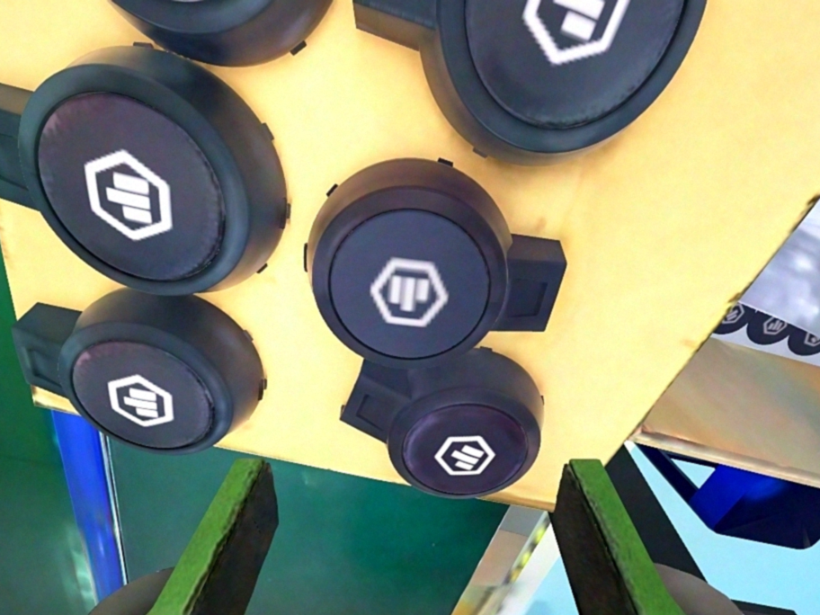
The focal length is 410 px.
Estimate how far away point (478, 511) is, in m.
0.43
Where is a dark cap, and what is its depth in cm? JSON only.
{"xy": [418, 299], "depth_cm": 16.6}
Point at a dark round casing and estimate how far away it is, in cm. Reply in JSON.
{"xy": [494, 444], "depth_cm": 20.9}
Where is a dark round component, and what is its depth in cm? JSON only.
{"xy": [201, 178], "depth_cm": 14.5}
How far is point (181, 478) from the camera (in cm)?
41.6
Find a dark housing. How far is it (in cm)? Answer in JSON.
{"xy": [517, 262], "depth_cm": 16.9}
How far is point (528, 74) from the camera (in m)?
0.13
